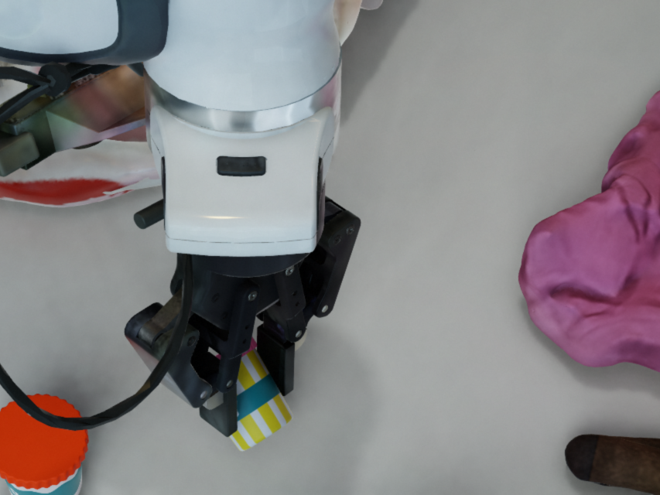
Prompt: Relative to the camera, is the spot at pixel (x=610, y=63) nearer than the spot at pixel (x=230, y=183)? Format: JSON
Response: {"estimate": false}

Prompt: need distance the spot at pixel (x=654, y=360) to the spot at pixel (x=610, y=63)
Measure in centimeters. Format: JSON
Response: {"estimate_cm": 23.9}

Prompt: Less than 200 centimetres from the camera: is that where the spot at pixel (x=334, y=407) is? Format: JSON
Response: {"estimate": true}

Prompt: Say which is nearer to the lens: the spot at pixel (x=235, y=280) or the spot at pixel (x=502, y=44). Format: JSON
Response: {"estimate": "spot at pixel (x=235, y=280)"}

